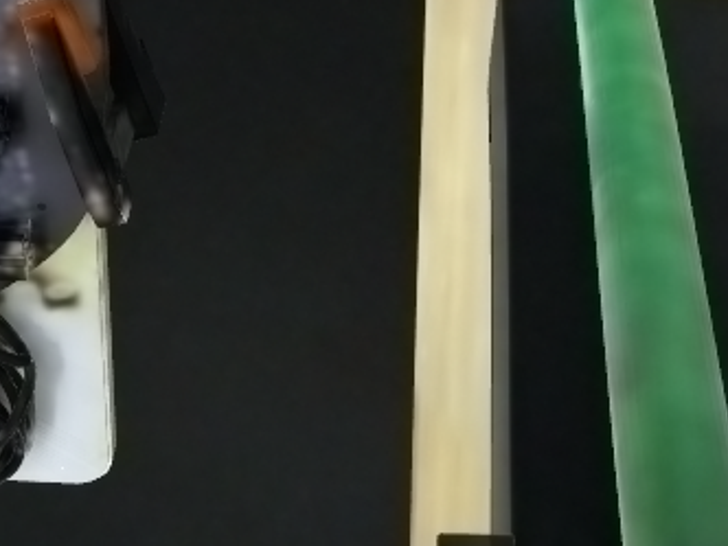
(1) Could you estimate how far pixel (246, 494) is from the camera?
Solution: It's 193.9 centimetres away.
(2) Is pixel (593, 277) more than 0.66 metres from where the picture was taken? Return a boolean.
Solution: false
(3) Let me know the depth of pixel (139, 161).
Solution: 170.6 centimetres or so.
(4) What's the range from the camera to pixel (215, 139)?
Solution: Pixel (215, 139) sits about 168.9 centimetres away.
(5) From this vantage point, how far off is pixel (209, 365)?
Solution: It's about 184.2 centimetres away.
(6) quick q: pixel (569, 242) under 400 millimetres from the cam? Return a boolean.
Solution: true
